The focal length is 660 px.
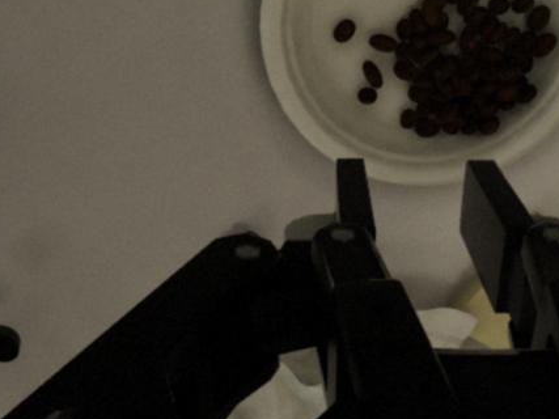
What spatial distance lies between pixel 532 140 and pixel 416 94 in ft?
0.191

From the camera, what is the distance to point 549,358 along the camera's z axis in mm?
100

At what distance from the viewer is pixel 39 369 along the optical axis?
406 mm

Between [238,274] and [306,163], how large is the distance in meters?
0.218

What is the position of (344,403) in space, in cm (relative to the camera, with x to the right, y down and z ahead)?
(0.9, 2.7, 9.3)

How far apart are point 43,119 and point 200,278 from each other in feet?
0.783

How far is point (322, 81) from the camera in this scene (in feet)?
0.998

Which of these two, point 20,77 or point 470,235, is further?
point 20,77

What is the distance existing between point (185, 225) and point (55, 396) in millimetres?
262

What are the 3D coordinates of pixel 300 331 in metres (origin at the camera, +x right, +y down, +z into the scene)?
(0.004, 0.023, 0.128)

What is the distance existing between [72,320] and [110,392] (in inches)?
12.30

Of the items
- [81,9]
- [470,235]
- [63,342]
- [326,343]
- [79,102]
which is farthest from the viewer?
[63,342]

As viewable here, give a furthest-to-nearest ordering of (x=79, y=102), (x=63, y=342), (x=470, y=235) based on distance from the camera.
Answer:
(x=63, y=342), (x=79, y=102), (x=470, y=235)

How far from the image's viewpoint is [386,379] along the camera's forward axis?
86 mm

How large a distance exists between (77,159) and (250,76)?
99 millimetres

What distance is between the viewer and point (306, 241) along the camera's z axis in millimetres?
136

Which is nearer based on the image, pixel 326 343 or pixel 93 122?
pixel 326 343

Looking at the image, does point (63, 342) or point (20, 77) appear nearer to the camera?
point (20, 77)

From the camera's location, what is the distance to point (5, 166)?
338mm

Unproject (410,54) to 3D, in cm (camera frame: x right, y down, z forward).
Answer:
(5.9, -7.0, 29.3)

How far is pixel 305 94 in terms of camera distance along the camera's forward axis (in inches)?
11.75

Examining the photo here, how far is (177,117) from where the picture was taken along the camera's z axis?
12.64 inches

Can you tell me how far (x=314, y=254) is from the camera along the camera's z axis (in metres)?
0.125
